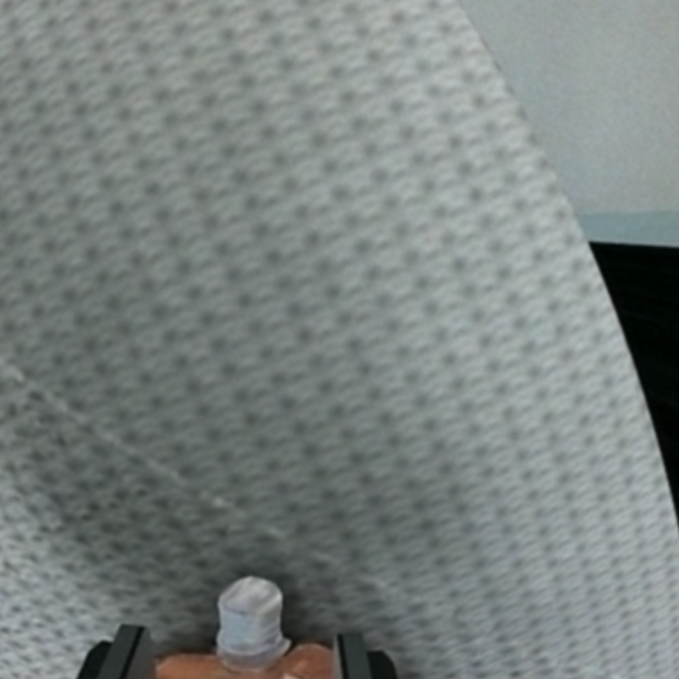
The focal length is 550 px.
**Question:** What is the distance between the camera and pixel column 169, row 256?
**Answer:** Approximately 14.8 cm.

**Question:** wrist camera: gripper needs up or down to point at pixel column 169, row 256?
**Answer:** Camera frame says up.

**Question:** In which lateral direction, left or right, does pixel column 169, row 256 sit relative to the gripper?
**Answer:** I'd say left.

